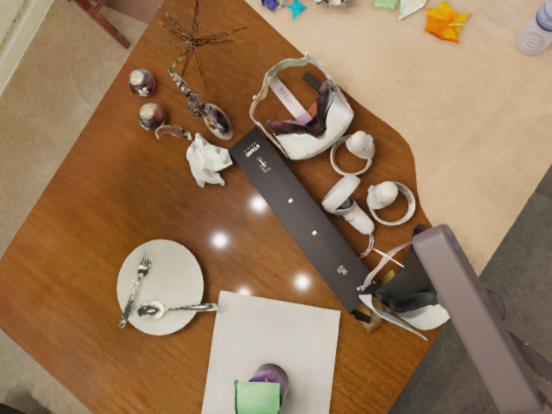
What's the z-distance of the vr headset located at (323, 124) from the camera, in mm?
773
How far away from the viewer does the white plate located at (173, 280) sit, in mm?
889
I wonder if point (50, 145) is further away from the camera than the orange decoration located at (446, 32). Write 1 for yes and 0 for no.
1
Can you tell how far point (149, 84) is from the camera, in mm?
927
